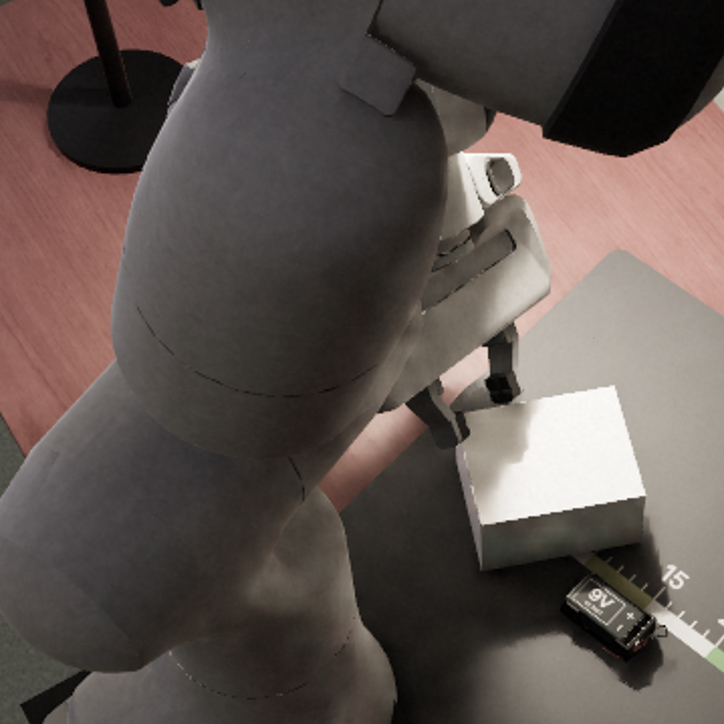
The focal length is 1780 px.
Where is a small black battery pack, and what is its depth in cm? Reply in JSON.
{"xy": [624, 636], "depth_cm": 112.2}
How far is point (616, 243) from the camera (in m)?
1.304
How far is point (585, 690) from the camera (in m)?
1.126
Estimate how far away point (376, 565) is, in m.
1.177
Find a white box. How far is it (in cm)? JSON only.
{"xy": [587, 476], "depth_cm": 113.3}
